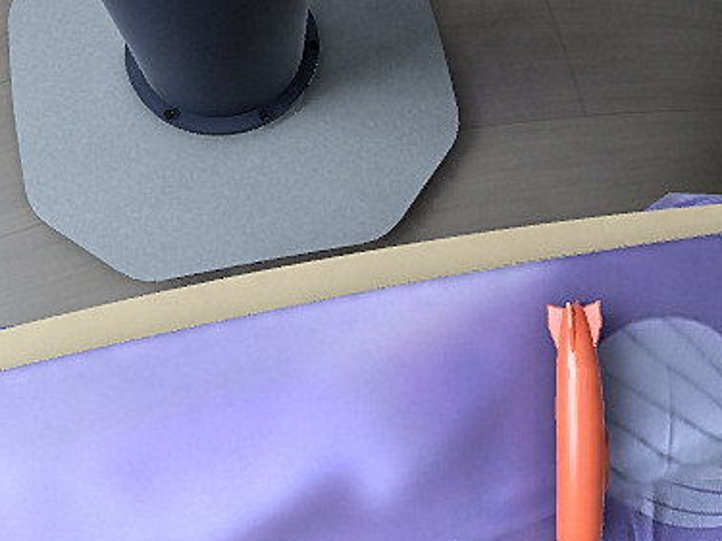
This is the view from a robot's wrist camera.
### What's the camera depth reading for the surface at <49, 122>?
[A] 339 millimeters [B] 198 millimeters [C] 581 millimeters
[C] 581 millimeters

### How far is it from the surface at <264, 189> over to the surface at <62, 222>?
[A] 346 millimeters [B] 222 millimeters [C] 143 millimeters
[B] 222 millimeters

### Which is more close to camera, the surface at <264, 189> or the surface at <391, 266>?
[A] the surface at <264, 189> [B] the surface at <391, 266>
[B] the surface at <391, 266>

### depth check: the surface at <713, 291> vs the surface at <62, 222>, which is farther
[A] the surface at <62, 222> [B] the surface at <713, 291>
[A] the surface at <62, 222>

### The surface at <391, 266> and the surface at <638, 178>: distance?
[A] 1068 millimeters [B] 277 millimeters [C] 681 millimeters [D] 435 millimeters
[C] 681 millimeters

